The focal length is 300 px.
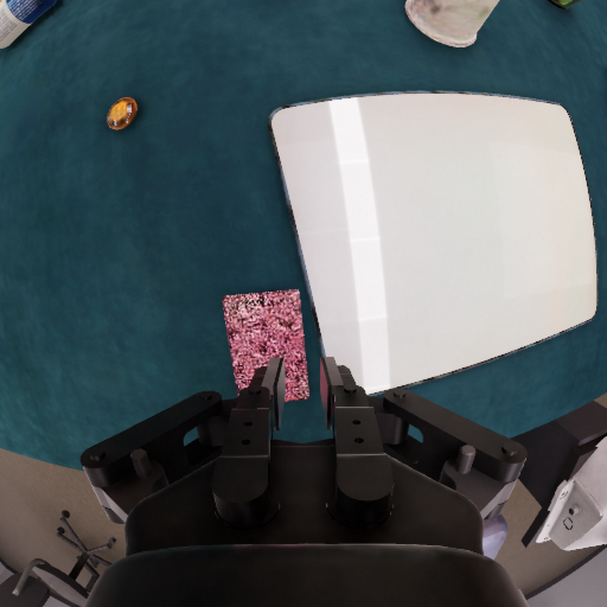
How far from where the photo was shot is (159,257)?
0.210m

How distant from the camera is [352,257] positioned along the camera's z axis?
206 millimetres

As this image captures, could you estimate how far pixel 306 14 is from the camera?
17.1 cm

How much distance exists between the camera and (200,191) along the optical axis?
202mm

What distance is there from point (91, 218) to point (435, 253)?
0.915 ft

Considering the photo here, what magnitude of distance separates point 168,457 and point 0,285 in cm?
33.0

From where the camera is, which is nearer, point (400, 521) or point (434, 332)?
point (400, 521)

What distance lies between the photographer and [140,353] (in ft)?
0.738

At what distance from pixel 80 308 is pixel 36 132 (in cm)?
19.8

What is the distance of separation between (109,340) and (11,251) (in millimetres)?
165

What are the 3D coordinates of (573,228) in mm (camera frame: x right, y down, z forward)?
(258, -72, 199)

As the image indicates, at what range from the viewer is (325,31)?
0.175 meters

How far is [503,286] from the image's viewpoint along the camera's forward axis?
8.24 inches

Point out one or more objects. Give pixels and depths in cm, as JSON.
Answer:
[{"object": "shiny amber disc", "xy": [121, 116], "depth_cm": 17.9}, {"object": "whiteboard", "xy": [461, 251], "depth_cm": 20.4}]

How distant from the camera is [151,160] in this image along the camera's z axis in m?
0.196

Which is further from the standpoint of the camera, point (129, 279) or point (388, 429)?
point (129, 279)

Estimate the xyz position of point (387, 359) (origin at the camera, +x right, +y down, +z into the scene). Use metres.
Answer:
(0.064, 0.043, 0.220)

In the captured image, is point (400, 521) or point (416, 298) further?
point (416, 298)
